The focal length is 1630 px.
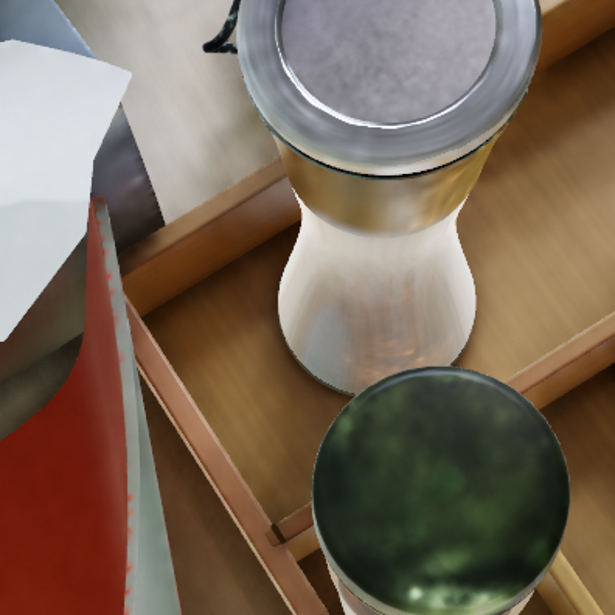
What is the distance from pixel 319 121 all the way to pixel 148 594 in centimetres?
12.9

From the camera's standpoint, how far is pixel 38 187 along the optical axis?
14.98 inches

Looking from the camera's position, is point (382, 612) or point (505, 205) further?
point (505, 205)

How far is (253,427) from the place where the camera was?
511 millimetres

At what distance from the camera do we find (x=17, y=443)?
0.513 meters

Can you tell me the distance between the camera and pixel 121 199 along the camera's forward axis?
462mm

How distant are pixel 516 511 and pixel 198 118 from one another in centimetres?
26.5

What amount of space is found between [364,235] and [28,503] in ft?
0.567

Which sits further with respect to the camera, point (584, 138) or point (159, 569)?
point (584, 138)

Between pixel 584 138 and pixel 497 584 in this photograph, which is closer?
pixel 497 584

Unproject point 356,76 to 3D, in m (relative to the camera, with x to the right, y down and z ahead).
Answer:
(0.010, -0.047, 0.340)

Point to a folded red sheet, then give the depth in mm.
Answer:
(70, 531), 500 mm

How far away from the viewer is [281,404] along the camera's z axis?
51.3 cm

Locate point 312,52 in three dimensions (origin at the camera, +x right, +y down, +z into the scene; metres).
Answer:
(0.001, -0.053, 0.342)

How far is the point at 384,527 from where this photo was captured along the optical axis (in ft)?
1.051

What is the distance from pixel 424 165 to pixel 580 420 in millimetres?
194

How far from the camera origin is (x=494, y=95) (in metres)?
0.337

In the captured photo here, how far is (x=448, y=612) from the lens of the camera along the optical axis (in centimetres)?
31.7
